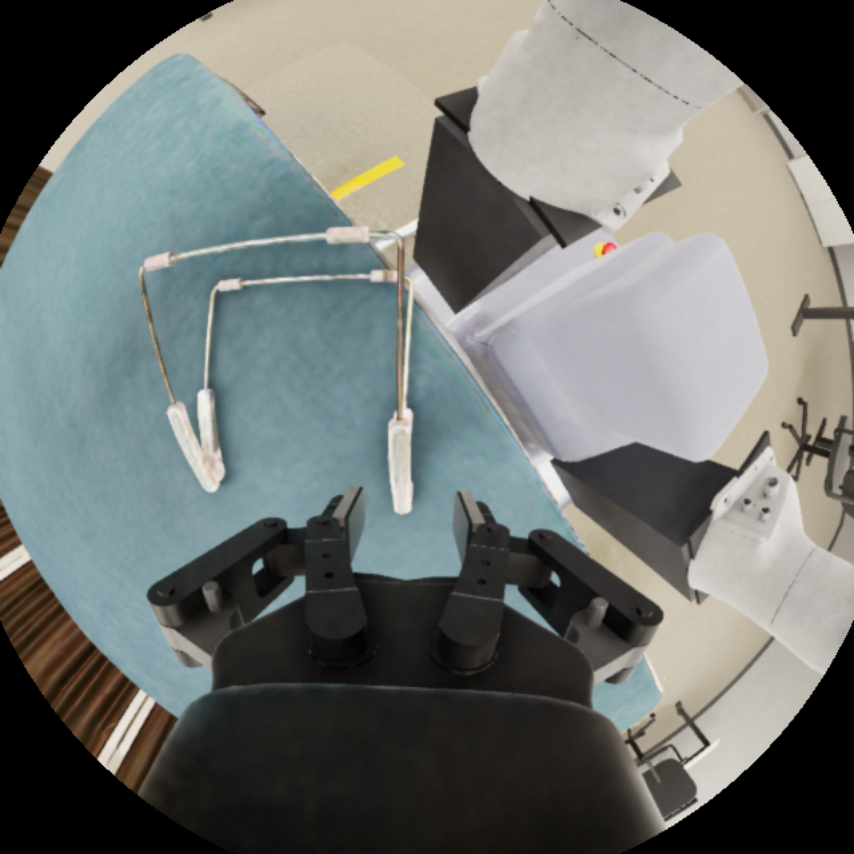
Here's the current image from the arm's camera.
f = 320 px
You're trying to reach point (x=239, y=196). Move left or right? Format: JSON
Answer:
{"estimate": "left"}
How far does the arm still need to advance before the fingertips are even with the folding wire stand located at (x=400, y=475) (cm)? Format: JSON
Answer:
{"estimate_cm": 4.7}
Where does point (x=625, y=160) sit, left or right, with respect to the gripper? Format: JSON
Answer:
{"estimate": "right"}
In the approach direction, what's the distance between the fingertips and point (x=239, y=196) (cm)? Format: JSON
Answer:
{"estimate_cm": 6.9}
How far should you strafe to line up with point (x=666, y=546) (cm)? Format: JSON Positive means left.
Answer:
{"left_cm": -32.1}
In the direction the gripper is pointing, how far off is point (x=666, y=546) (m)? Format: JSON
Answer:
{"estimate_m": 0.133}
